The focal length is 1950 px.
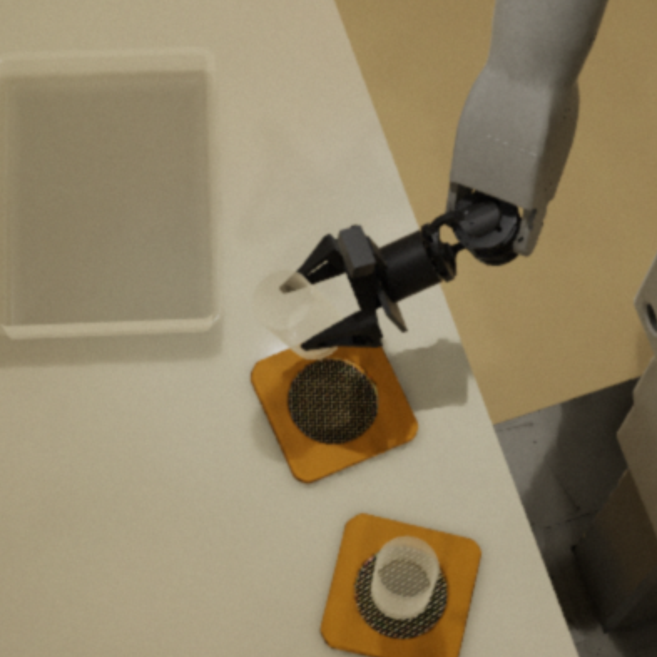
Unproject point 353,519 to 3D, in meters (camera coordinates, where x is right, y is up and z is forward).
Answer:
(0.026, -0.200, 2.048)

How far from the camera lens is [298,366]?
6.888 ft

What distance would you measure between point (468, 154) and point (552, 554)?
33.48 inches

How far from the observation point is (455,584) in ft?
6.653

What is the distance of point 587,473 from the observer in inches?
102.35

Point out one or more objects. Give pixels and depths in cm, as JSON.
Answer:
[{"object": "clear plastic tray", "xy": [59, 199], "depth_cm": 216.2}, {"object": "clear glass", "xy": [286, 310], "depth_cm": 200.6}, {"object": "wooden coaster", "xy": [326, 420], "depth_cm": 208.5}]

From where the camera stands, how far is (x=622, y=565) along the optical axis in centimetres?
231.3

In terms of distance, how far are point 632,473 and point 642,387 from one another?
0.175 meters

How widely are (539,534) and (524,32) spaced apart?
948 mm

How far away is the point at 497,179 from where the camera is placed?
1.870 meters

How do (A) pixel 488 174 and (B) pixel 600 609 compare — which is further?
(B) pixel 600 609

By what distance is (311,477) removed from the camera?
206.1 centimetres

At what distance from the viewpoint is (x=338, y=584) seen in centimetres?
202.6

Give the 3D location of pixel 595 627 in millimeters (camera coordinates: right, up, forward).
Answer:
(349, -390, 2538)

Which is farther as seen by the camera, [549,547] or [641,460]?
[549,547]

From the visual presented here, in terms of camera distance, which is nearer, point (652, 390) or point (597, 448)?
point (652, 390)

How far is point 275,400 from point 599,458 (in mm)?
675

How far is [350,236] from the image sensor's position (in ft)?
6.105
